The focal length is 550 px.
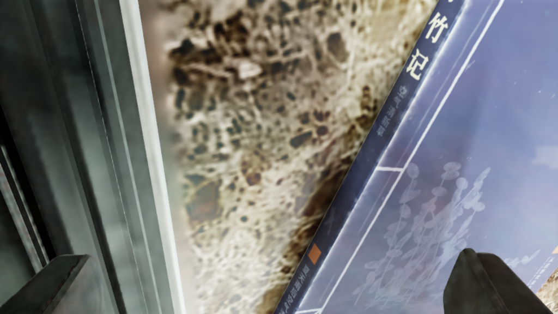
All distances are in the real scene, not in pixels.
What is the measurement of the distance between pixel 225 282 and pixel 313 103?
0.054 m

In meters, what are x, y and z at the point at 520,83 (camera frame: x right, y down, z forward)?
(0.060, -0.018, 0.138)

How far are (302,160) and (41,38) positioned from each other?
0.063 meters

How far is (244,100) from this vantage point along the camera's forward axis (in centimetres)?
11.1

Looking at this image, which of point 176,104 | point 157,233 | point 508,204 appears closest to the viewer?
point 176,104

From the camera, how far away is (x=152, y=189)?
136 millimetres

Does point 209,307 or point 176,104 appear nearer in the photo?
point 176,104

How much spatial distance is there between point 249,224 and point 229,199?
1.2 centimetres

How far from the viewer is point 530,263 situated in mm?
209

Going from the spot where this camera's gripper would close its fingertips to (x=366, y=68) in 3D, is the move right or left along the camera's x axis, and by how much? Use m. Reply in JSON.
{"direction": "right", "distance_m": 0.022}

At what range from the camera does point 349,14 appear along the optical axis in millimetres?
111

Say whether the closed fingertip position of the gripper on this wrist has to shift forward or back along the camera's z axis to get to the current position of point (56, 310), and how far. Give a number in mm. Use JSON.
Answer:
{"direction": "back", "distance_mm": 19}

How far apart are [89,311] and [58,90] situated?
52 mm

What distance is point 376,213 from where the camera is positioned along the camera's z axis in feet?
0.470

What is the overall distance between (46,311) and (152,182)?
5.3cm

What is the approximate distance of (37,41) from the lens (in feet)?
0.356

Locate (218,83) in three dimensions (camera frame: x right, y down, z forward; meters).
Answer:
(-0.012, -0.014, 0.106)

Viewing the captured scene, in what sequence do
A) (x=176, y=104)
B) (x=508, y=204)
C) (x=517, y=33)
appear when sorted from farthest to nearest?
(x=508, y=204) → (x=517, y=33) → (x=176, y=104)

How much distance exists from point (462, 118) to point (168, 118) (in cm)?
7.3

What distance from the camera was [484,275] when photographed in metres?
0.089

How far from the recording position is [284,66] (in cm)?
11.1

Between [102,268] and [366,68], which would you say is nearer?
[366,68]

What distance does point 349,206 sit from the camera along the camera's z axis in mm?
138

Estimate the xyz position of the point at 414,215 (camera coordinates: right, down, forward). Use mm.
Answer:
(37, 16, 152)

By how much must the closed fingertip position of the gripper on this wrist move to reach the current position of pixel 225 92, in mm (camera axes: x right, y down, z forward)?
(-8, -35, 4)

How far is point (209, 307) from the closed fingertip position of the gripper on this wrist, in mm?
49

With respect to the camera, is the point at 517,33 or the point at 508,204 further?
the point at 508,204
